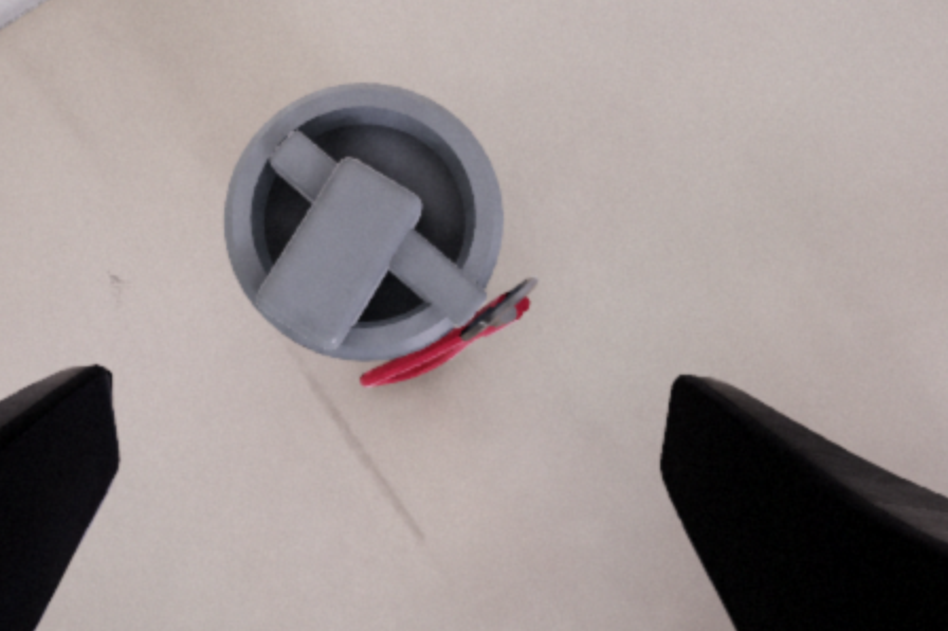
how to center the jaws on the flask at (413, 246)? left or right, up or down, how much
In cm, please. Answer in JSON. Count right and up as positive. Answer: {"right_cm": 0.3, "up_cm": 0.8}
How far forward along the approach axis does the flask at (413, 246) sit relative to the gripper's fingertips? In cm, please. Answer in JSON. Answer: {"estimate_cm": 7.3}
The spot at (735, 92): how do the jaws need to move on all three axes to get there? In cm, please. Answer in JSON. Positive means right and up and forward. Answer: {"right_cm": 16.2, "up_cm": 2.9, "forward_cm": 24.8}
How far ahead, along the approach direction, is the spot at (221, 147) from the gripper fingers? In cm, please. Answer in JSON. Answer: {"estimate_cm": 23.2}
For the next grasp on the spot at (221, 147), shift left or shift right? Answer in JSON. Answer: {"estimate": "left"}
